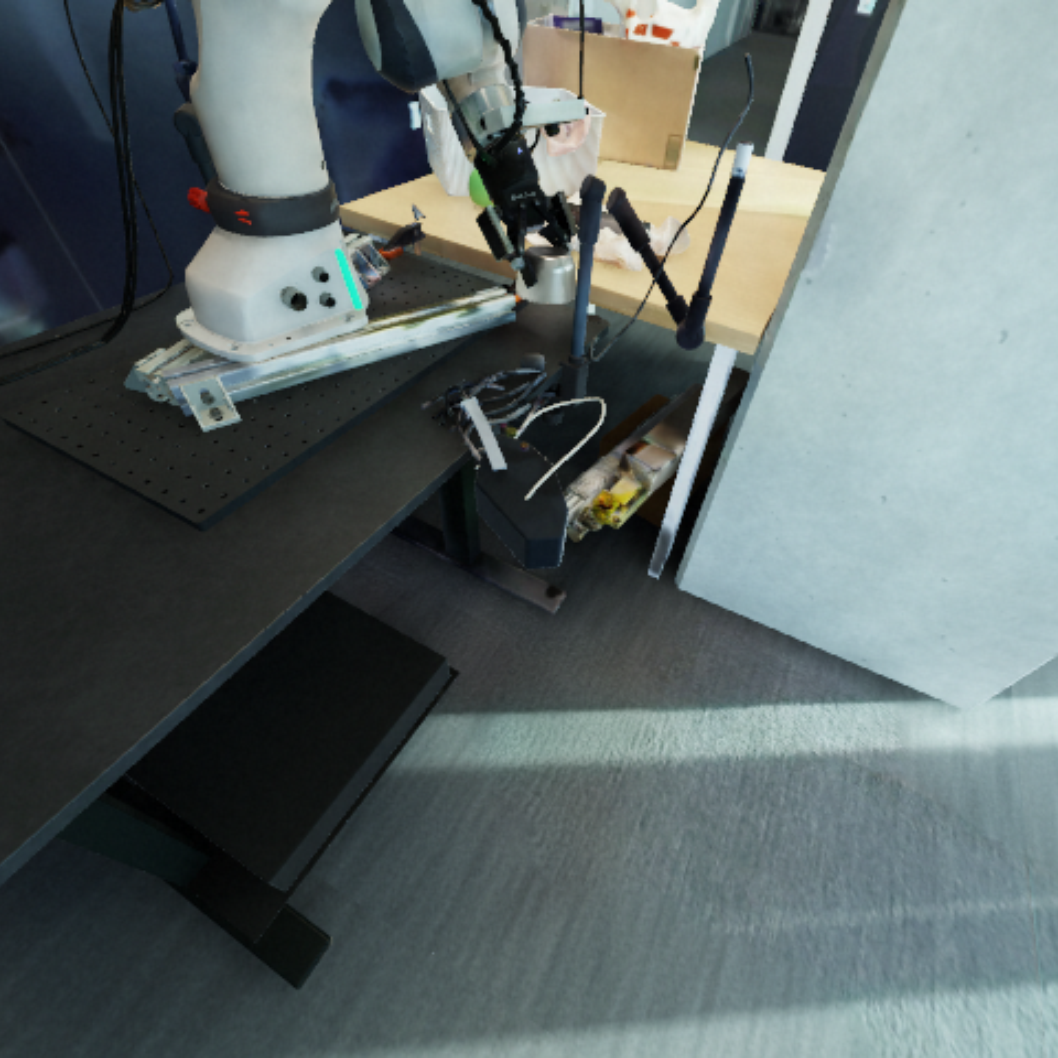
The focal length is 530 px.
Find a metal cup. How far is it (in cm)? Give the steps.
Position in the image: (554, 283)
Edge pixels: (544, 245), (544, 303)
Size in pixels = 303 - 245 = 58 px
True size ≈ 7.7 cm
Distance from the camera = focal length × true size / size in pixels = 530 × 7.7 / 58 = 70.4 cm
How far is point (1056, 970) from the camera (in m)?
0.954
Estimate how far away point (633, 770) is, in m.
1.113
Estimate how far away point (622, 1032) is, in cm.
84.2
